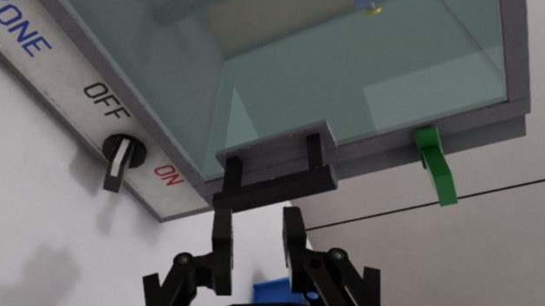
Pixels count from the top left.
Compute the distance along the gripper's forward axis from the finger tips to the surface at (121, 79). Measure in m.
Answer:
0.059
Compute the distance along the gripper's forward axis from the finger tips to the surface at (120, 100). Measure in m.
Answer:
0.071
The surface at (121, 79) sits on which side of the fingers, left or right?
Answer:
left
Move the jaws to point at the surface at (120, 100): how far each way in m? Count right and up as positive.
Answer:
[-0.077, +0.032]
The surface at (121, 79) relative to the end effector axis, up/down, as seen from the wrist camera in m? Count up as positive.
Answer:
+0.050
